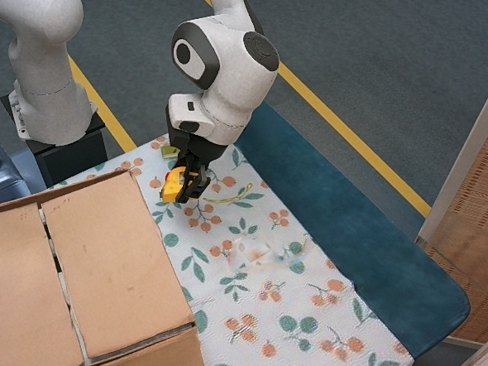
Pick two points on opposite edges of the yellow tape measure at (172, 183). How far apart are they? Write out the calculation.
True size: about 7.3 cm
Endpoints: (165, 201), (179, 167)
Apparent size = sqrt((179 - 165)^2 + (201 - 167)^2) = 37 px
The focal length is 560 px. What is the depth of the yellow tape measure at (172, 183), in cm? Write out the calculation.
Depth = focal length * true size / apparent size = 560 * 7.3 / 37 = 110.5 cm
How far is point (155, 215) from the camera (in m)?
1.17
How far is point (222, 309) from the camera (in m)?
1.05
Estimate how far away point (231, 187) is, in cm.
121.8
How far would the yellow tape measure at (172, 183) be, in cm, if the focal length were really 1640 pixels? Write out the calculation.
Depth = focal length * true size / apparent size = 1640 * 7.3 / 37 = 323.6 cm
